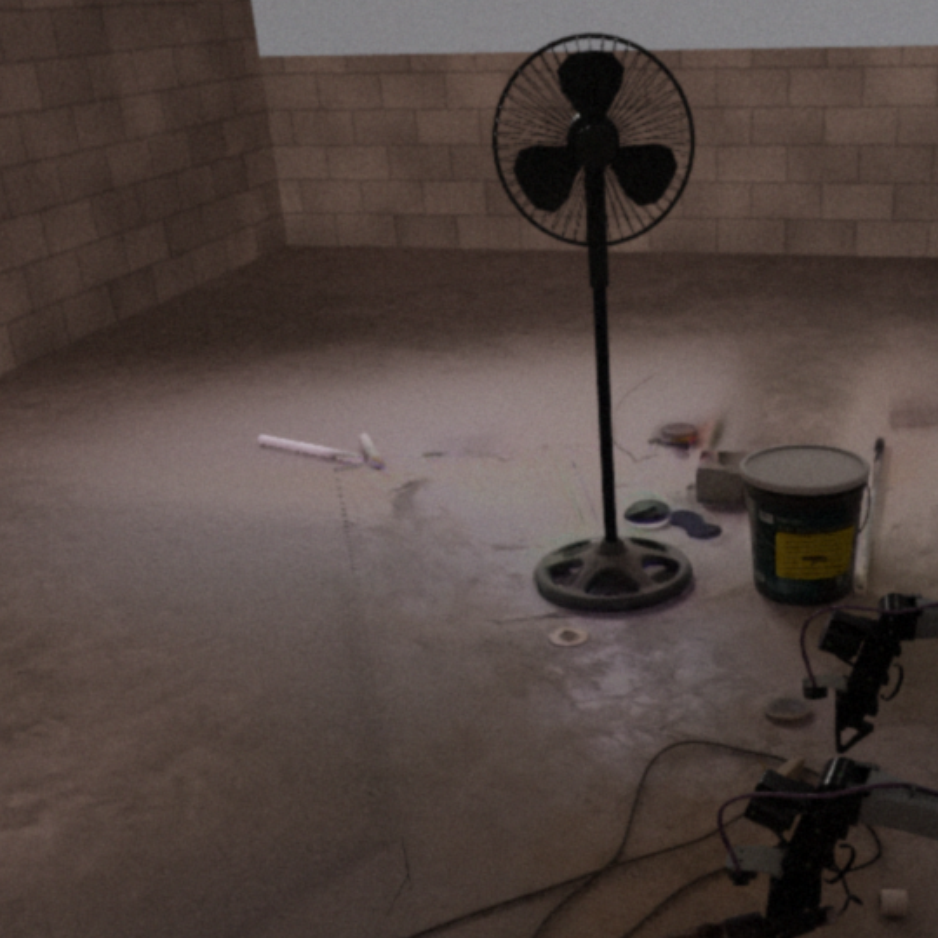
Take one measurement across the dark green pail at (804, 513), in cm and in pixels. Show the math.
Actual size ≈ 44.1 cm
Edges: (804, 443), (804, 606)
Size in the image = 606 − 443 = 163 px
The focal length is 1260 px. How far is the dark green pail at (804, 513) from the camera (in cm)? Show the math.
Depth = focal length × actual size / size in the image = 1260 × 44.1 / 163 = 340.9 cm
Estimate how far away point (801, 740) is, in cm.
265.3
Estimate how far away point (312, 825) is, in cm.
242.6
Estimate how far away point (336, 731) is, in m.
2.73
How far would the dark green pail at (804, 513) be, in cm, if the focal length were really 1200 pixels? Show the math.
Depth = focal length × actual size / size in the image = 1200 × 44.1 / 163 = 324.7 cm
